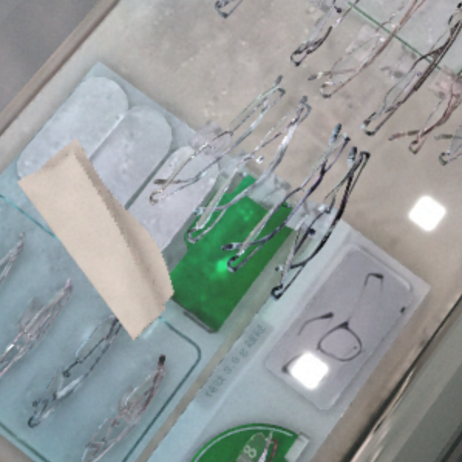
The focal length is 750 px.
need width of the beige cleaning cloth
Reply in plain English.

Approximately 5.5 centimetres.

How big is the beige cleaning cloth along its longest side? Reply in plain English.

I'd guess 14.7 centimetres.

